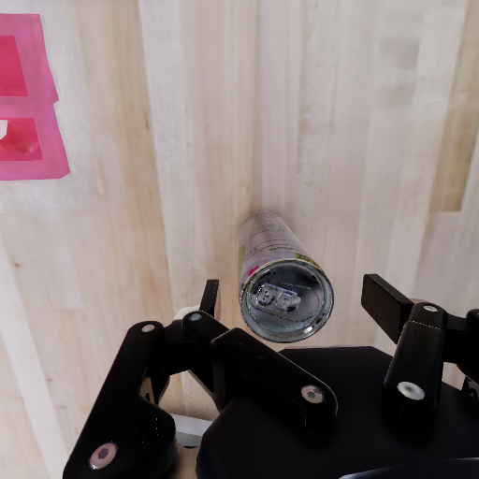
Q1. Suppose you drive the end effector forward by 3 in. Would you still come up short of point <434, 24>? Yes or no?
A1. yes

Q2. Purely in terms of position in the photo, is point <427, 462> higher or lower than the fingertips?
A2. lower

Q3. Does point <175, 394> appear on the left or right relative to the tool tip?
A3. left

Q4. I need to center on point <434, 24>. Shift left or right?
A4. right

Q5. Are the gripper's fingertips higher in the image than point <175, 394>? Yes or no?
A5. yes

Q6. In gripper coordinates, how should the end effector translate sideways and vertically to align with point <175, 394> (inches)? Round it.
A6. left by 4 in, down by 8 in

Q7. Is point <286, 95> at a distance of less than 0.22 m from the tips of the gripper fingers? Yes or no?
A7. yes

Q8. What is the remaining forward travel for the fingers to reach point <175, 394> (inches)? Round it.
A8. 4 in

